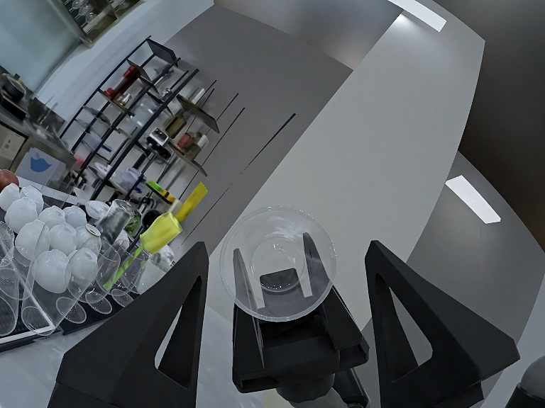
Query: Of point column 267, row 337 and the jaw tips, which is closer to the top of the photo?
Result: The jaw tips are closer to the top edge than point column 267, row 337.
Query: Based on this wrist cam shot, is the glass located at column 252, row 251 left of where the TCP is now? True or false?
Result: True.
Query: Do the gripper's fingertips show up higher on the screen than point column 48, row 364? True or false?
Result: True.
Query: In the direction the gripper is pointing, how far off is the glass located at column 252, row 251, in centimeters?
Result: 3.3 cm in the pointing direction.
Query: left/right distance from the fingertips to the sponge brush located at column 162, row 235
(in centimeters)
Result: Roughly 20.6 cm to the left.
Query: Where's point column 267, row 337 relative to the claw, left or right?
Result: Point column 267, row 337? left.
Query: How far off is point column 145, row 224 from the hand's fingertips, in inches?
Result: It's 16.8 in.
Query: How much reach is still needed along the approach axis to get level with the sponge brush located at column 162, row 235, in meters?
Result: Roughly 0.225 m ahead of the tips.
